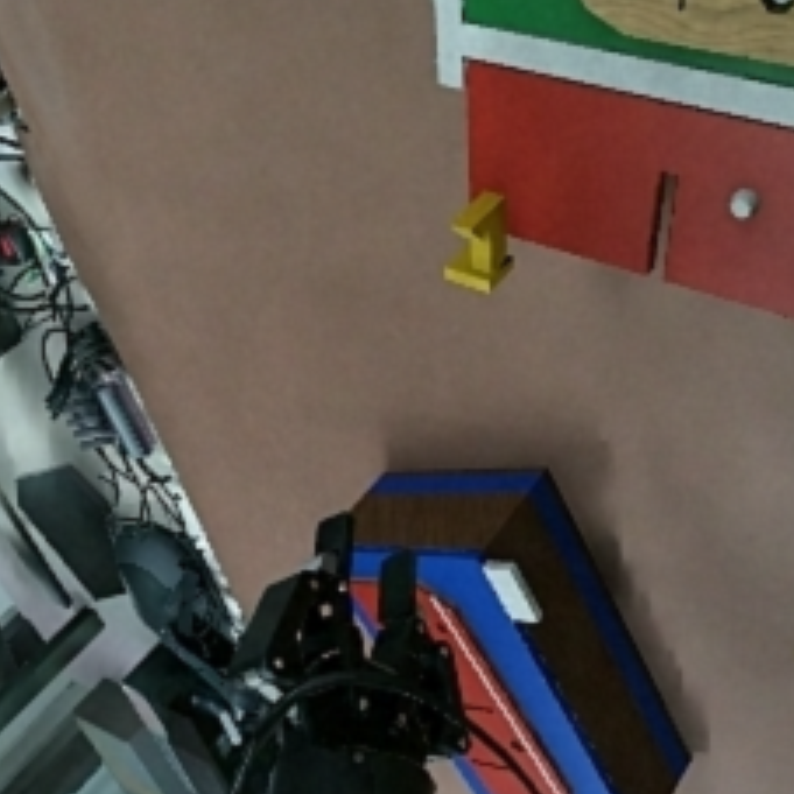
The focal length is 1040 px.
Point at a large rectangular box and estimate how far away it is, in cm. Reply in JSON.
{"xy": [606, 746], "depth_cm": 83.0}
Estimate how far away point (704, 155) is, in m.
0.438
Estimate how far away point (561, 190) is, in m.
0.490
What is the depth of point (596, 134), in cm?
46.0
